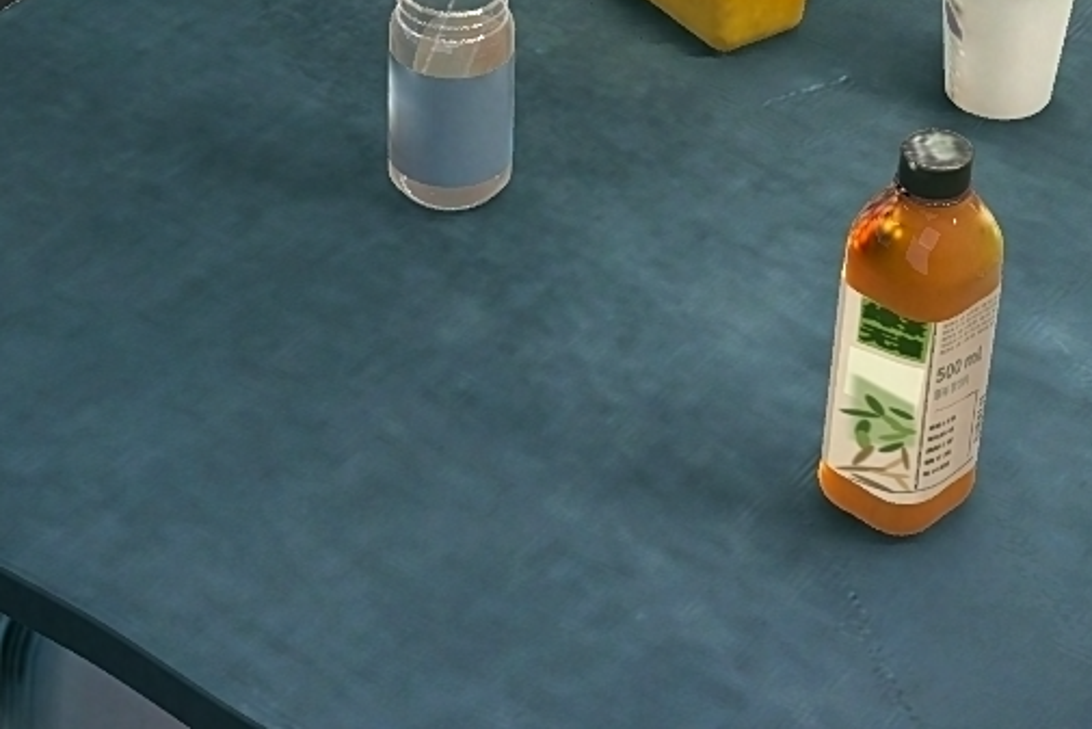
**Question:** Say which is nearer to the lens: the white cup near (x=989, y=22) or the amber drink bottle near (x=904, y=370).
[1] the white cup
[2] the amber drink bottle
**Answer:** 2

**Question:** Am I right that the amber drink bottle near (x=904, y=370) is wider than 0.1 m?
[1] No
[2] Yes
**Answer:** 1

